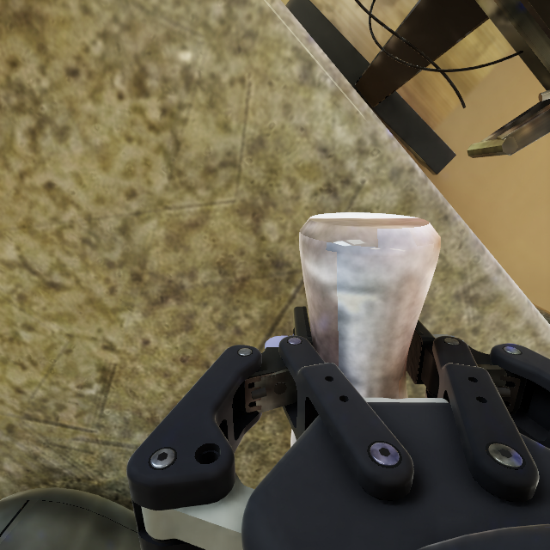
Prompt: Looking at this photo, is the surface at (58, 372) farther from the camera than the surface at (169, 10)? Write 1 for yes and 0 for no.
Response: 1

Prompt: Less than 40 centimeters from the camera: is that where the surface at (177, 136) is? Write 1 for yes and 0 for no.
Response: 1

Prompt: How far does the camera sit from the surface at (170, 33), in cm? A rough figure will do. Answer in a sentence.
Response: I'd estimate 18 centimeters.

Prompt: What distance is the surface at (82, 387) from the camera at, in cm? A rough figure will do. Tell me briefly.
Response: Somewhere near 24 centimeters.

